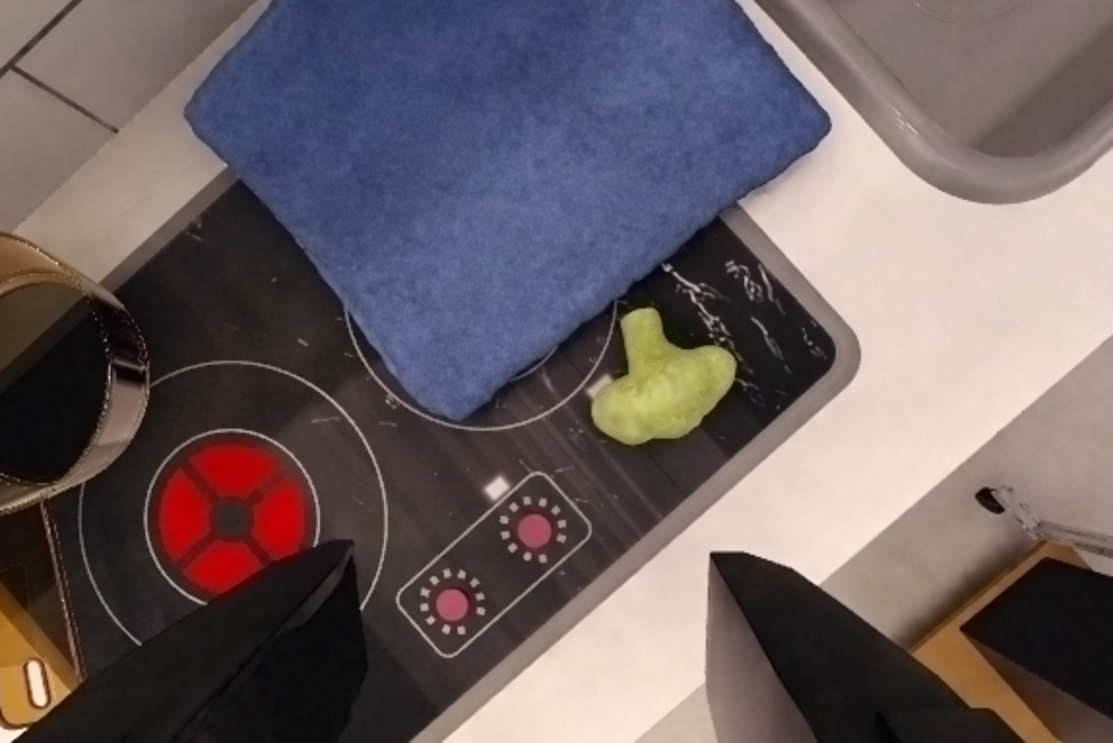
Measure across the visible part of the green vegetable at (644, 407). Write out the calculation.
Real span ≈ 3.2 cm
Edge pixels: (624, 443), (679, 347)
Span in the image = √((679 − 624)² + (443 − 347)²) = 111 px
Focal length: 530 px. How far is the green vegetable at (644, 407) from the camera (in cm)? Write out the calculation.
Distance = focal length × real span / span in the image = 530 × 3.2 / 111 = 15.3 cm
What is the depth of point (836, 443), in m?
0.17
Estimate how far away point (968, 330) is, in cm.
17.2
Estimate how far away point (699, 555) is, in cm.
17.6
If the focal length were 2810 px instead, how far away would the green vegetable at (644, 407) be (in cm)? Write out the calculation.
Distance = focal length × real span / span in the image = 2810 × 3.2 / 111 = 81.0 cm
